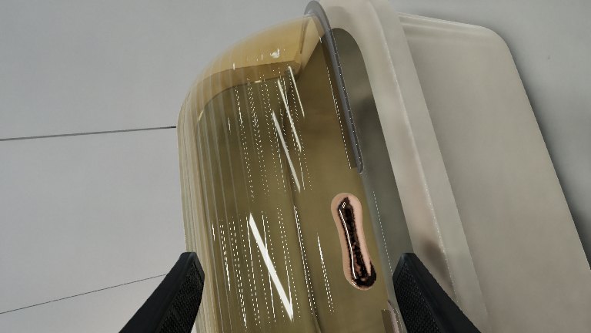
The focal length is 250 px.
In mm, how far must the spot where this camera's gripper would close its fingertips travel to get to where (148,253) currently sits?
579

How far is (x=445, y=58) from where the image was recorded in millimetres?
160

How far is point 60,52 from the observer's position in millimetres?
312

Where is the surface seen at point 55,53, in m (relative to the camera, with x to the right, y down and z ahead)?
(-0.305, -0.143, 0.311)

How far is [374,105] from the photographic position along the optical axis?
0.353 metres

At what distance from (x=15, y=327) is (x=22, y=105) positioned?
1.904ft

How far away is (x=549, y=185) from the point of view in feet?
0.544

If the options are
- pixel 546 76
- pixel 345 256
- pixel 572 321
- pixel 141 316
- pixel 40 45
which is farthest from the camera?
pixel 40 45

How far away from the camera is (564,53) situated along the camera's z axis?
0.539 ft

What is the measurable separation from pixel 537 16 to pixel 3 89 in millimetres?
566

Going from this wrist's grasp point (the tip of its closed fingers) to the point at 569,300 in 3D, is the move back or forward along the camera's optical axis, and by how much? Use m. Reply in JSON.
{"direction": "forward", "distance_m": 0.033}

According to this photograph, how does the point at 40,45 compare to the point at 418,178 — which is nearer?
the point at 418,178

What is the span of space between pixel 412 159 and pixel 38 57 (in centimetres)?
44.5

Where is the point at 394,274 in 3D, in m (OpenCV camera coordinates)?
(0.048, 0.052, 0.118)

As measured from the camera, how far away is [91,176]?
0.417 meters

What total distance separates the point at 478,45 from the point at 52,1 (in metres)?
0.438

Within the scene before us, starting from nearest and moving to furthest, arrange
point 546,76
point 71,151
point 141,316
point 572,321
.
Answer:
point 141,316
point 572,321
point 546,76
point 71,151

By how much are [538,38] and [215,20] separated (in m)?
0.350

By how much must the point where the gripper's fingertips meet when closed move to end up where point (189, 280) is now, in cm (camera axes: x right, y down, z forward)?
(-4.6, 0.1, -1.2)

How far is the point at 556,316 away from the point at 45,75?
1.805 feet

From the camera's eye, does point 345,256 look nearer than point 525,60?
Yes

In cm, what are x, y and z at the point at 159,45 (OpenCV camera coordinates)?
(-18.8, -16.8, 34.0)

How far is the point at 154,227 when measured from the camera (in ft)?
1.718

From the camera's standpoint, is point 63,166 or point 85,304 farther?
point 85,304

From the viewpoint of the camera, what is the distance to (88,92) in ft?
1.137

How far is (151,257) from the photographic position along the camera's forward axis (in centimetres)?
57.1

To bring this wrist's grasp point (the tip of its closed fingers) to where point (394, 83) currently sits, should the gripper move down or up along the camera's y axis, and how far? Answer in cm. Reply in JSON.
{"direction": "up", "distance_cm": 8.9}
